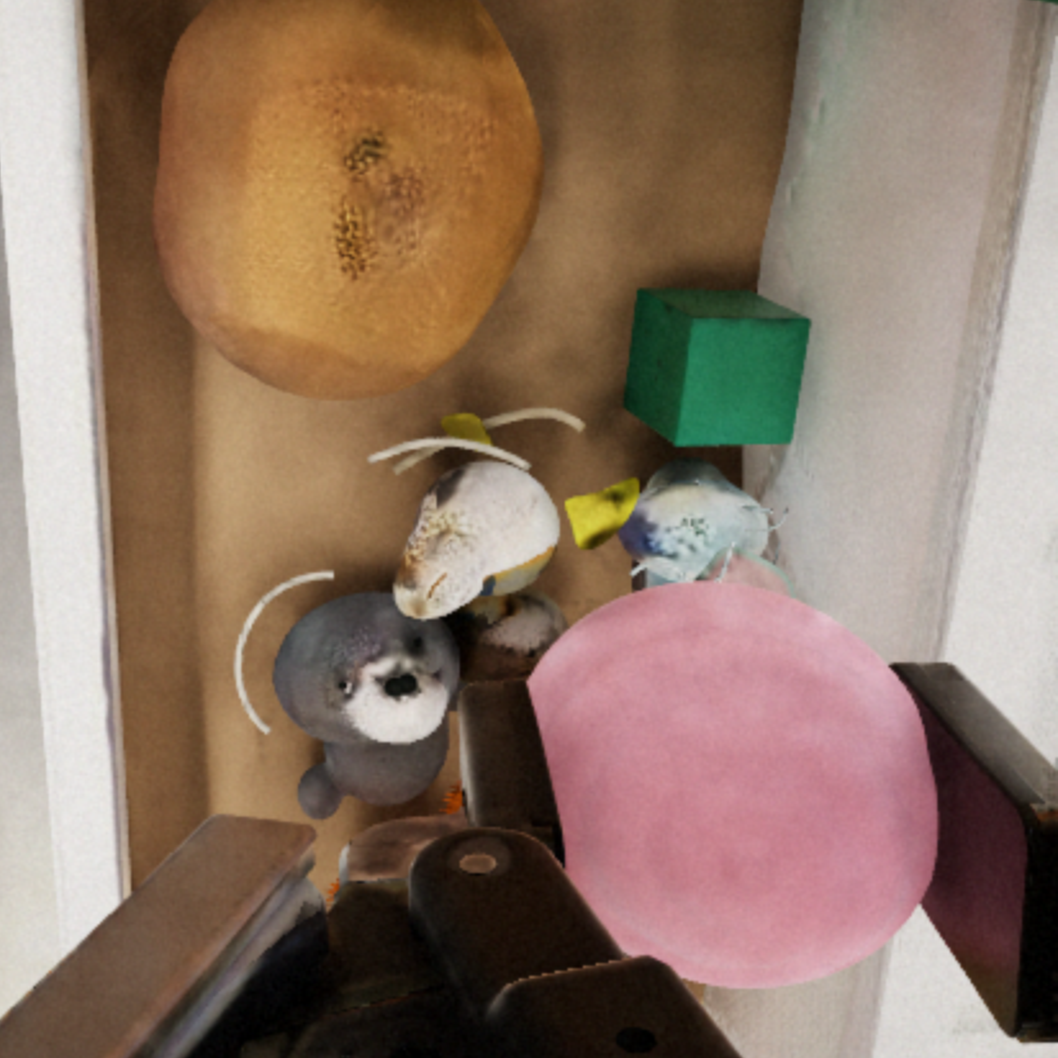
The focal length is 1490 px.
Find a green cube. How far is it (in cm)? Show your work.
Location: (712, 345)
Opposite edges: (629, 357), (801, 379)
Span in the image = √((801 − 629)² + (379 − 357)²) = 173 px
True span ≈ 4.0 cm
Distance = focal length × true span / span in the image = 1490 × 4.0 / 173 = 34.5 cm
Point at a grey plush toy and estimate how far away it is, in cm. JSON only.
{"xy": [365, 710], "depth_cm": 31.2}
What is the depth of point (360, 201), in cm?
24.4
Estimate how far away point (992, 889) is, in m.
0.132
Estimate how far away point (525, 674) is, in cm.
32.9
